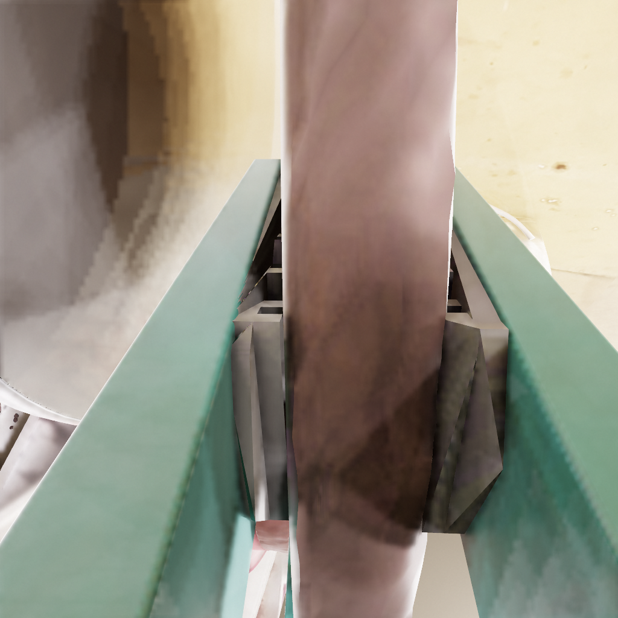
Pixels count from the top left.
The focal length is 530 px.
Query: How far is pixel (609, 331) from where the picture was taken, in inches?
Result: Estimated at 45.3 in.
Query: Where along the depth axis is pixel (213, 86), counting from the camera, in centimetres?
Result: That's 22.1 cm.
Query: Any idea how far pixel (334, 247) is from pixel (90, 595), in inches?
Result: Close to 1.0 in.
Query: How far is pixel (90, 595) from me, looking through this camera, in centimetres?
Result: Depth: 2.2 cm.
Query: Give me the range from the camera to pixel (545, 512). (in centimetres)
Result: Somewhere near 3.1 cm.
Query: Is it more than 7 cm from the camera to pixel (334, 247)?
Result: no
